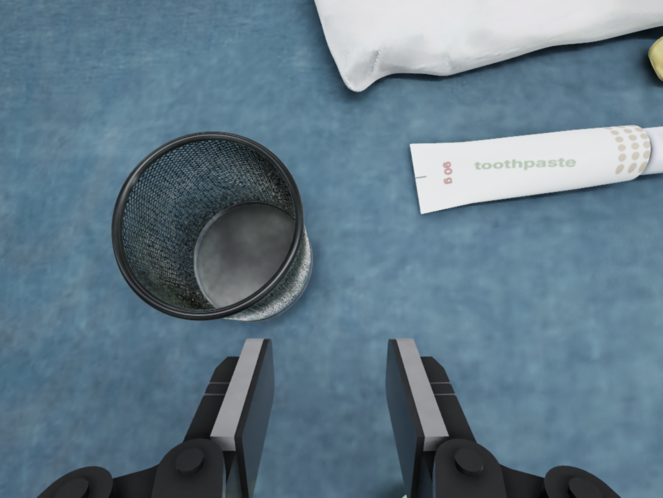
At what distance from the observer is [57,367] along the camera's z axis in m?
0.255

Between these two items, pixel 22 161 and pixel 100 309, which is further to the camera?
pixel 22 161

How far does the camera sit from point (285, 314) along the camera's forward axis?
263mm

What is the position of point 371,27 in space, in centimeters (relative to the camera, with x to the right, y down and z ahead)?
(2.9, -16.1, 28.1)

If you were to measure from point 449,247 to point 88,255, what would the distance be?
0.836ft

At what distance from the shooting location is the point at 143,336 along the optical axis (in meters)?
0.260

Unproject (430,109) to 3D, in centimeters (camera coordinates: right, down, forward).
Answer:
(7.6, -10.8, 29.8)

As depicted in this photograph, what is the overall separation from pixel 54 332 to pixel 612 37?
1.559ft

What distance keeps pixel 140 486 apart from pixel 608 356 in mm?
286

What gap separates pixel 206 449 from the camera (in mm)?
76

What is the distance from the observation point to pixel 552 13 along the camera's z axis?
28.0 centimetres

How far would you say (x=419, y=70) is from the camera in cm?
29.2

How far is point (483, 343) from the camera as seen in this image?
0.845 ft

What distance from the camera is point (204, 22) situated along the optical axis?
31.7cm

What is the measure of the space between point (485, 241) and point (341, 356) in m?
0.129

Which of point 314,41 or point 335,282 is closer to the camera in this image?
point 335,282

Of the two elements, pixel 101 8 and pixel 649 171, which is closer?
pixel 649 171
